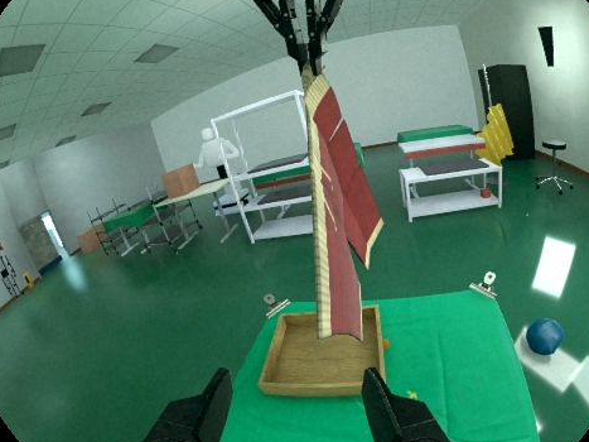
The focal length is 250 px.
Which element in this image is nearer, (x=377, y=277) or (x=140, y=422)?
(x=140, y=422)

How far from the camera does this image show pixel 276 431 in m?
0.33

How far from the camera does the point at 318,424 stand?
0.33 m

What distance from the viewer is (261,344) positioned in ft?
1.80

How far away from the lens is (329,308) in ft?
0.66

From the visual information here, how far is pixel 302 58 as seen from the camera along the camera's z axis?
0.24m

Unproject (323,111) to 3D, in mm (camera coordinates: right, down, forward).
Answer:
(36, -136, 288)

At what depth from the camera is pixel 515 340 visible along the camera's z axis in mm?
801

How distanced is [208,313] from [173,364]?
0.53 metres

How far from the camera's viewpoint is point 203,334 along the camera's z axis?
1.59m

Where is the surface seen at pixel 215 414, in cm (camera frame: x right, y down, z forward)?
(-2.9, 6.9, 6.7)

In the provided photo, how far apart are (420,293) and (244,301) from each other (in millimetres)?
1298

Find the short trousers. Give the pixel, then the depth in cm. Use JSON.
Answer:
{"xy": [360, 225], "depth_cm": 44.2}

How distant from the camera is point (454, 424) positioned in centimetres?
23.9

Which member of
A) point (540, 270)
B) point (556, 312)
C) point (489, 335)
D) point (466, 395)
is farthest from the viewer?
point (540, 270)

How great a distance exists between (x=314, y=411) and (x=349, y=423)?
0.231ft

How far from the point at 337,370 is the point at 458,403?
0.799ft

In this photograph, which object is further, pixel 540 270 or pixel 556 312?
pixel 540 270
